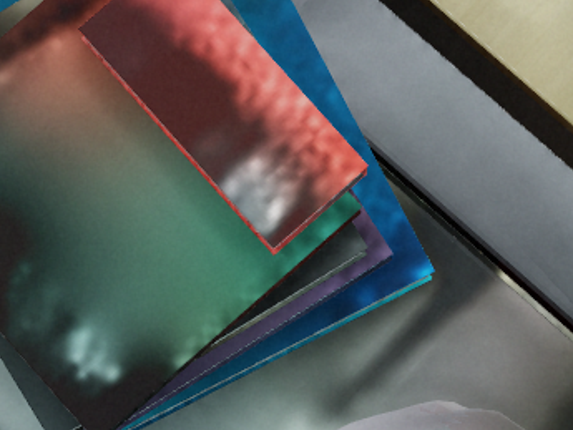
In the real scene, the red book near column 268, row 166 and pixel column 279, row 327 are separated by 0.12 meters, point to point.
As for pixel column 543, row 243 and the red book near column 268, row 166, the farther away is pixel column 543, row 243.
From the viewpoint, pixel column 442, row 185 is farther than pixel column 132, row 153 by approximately 0.88 meters.
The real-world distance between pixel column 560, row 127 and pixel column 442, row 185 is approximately 0.10 meters.
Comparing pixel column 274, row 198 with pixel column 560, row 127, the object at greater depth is pixel column 560, row 127.
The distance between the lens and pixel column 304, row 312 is 1.82 meters.
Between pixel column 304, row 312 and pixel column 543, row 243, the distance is 0.82 meters.
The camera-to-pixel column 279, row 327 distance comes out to 1.82 meters.
